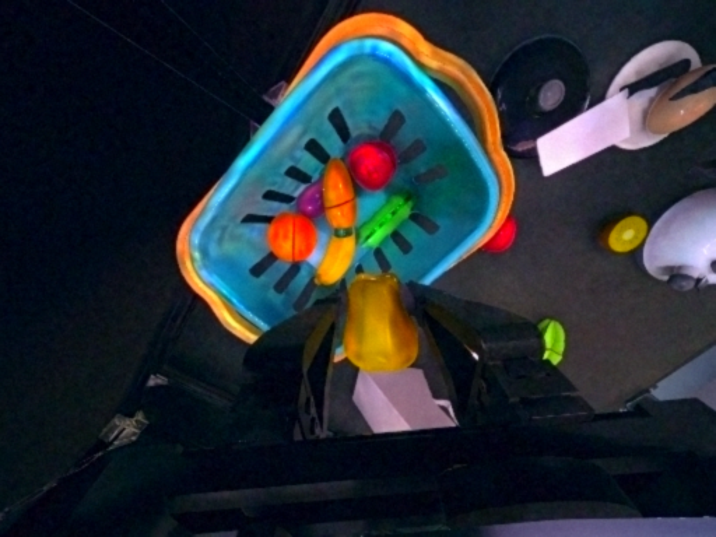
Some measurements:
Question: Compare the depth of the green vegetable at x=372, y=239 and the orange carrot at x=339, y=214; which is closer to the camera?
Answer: orange carrot

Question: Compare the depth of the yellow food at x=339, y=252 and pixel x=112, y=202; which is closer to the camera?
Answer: pixel x=112, y=202

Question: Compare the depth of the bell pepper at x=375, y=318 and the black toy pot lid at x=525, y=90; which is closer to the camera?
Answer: bell pepper

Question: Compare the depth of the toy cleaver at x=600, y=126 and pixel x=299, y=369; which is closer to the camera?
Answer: pixel x=299, y=369

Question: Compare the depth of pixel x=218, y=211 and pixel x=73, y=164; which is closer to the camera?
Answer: pixel x=73, y=164

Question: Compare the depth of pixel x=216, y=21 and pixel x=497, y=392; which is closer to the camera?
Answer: pixel x=497, y=392

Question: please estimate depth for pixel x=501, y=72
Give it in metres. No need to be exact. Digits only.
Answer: 0.24

